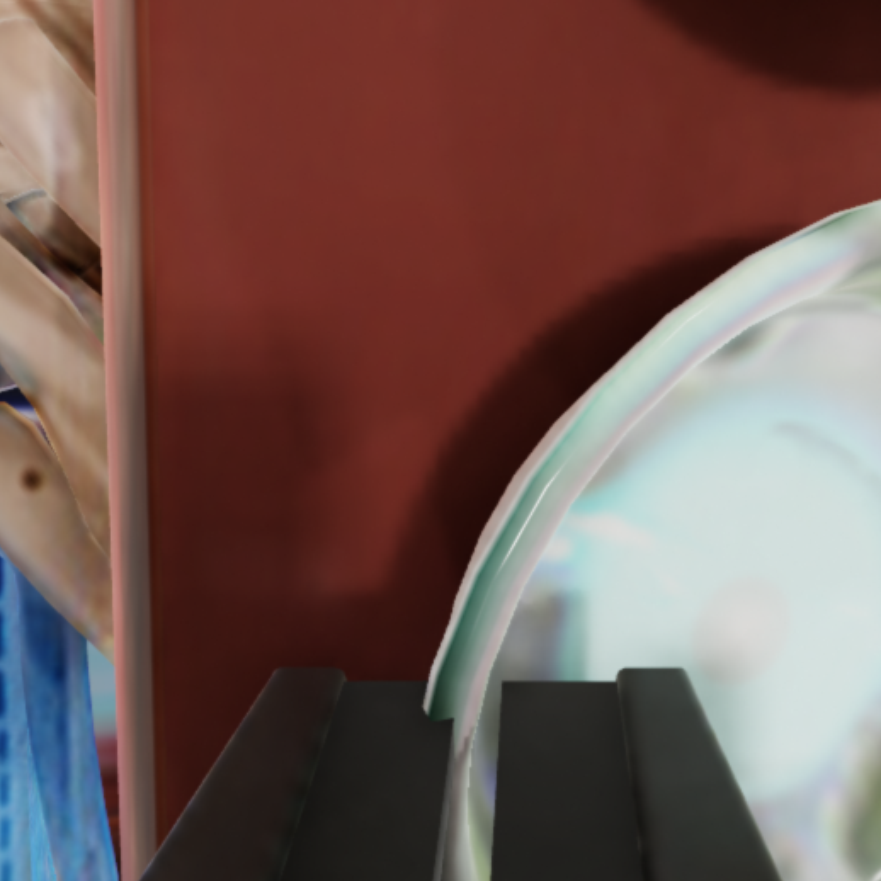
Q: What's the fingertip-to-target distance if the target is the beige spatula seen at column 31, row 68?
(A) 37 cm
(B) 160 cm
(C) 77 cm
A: A
